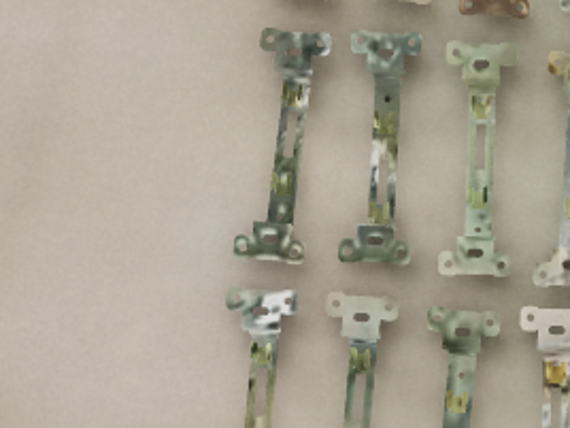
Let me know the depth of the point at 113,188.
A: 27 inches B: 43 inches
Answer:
B: 43 inches
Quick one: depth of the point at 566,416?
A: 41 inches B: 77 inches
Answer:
A: 41 inches
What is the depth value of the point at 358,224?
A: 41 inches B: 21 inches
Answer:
A: 41 inches
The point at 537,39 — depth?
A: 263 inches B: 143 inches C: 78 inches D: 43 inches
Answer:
D: 43 inches
